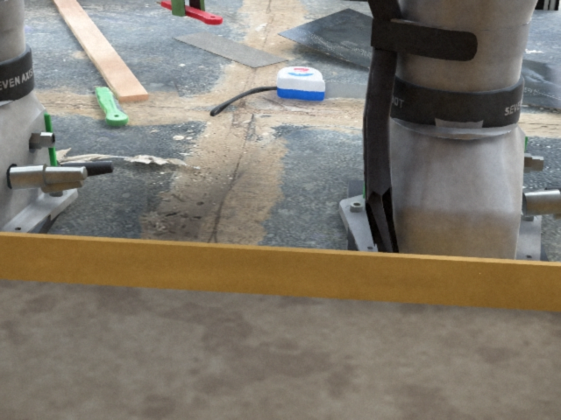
<question>The grey brown laminate strip at (236, 54) is how far from the camera?
a: 1878 mm
b: 1333 mm</question>
<answer>b</answer>
<question>Say whether the red utility knife at (206, 19) sits closer to the lens than the beige twisted strip at (83, 157) does.
a: No
b: Yes</question>
<answer>a</answer>
<question>Kindly provide the distance between the light wooden strip at (121, 87) and the spot at (499, 245).
a: 1077 mm
b: 614 mm</question>
<answer>b</answer>
<question>Tell me the distance from the viewpoint to the dark rectangular panel at (356, 50).
a: 1338 mm
b: 922 mm</question>
<answer>a</answer>
<question>Which of the two, the spot at (504, 212) or the light wooden strip at (121, 87), is further from the camera?
a: the spot at (504, 212)
b: the light wooden strip at (121, 87)</question>
<answer>b</answer>
<question>Do you think the green utility knife at (112, 103) or the spot at (499, 245) is closer to the camera?
a: the spot at (499, 245)
b: the green utility knife at (112, 103)</question>
<answer>a</answer>
<question>Tell me which of the spot at (183, 42) and the spot at (529, 253) is more distant from the lens.
a: the spot at (183, 42)
b: the spot at (529, 253)</question>
<answer>a</answer>
